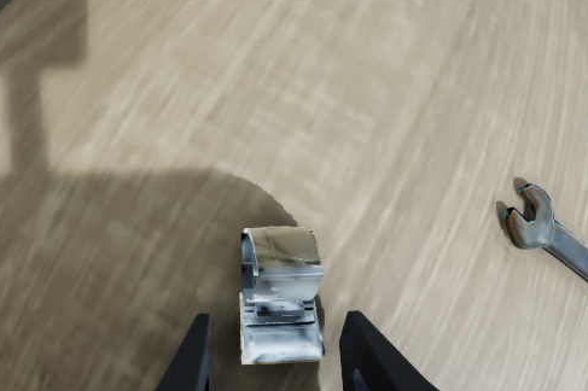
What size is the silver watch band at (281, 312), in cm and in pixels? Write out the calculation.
Real size ≈ 3.5 cm
Endpoints: (280, 226), (282, 362)
Size in the image = √((282 - 280)² + (362 - 226)²) = 136 px
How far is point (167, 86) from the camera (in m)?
0.129
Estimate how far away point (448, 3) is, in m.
0.139
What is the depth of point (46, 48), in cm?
13.4
